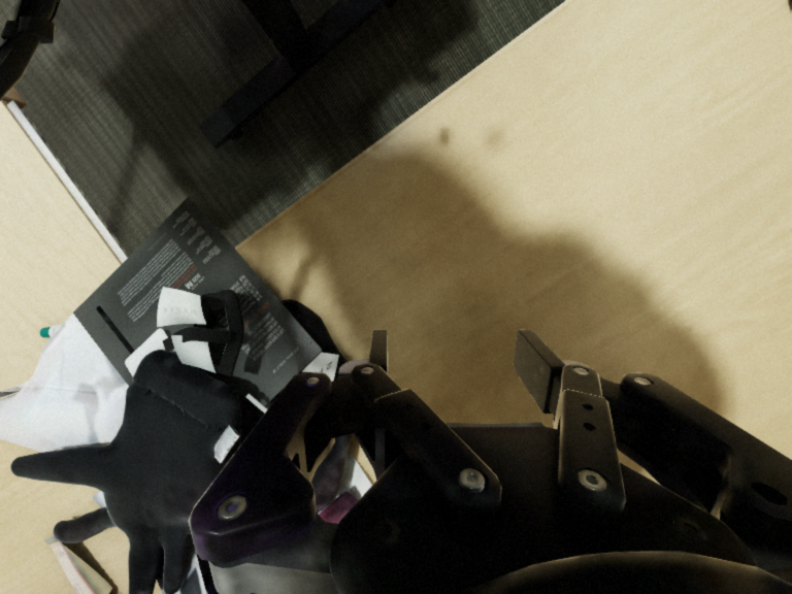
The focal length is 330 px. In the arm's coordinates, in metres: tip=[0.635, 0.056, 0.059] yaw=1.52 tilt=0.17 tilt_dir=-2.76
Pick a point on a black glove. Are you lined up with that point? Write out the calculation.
Black glove: pixel (137, 481)
Spot straight below the gripper: (439, 312)
Offset right in the image ≈ -0.209 m
Offset up in the image ≈ -0.115 m
Image right, in the arm's axes = (cos(yaw), sin(yaw)) = (cos(1.52), sin(1.52)) = (0.051, 0.999)
Image up, in the arm's axes = (-sin(yaw), cos(yaw)) = (-0.999, 0.051)
Move = offset right × image right + offset up × image up = -0.209 × (0.051, 0.999) + (-0.115) × (-0.999, 0.051) = (0.104, -0.215) m
Goal = tip + move = (0.635, 0.056) + (0.104, -0.215) = (0.739, -0.159) m
Length of the move = √(0.104² + (-0.215)²) = 0.239 m
Lined up (within 0.02 m)? 0.239 ≥ 0.02, so no
